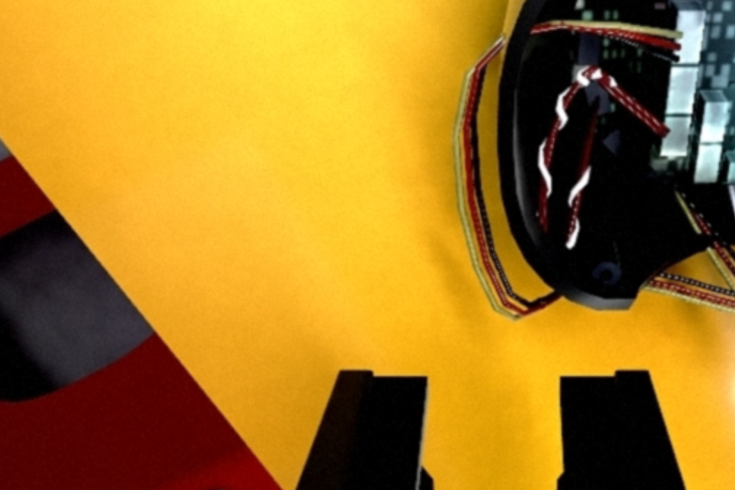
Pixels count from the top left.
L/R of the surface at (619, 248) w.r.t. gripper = right
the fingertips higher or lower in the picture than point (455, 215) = lower
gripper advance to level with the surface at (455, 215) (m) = 0.079
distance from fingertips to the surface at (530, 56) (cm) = 7.4
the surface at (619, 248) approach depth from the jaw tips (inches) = 2.1
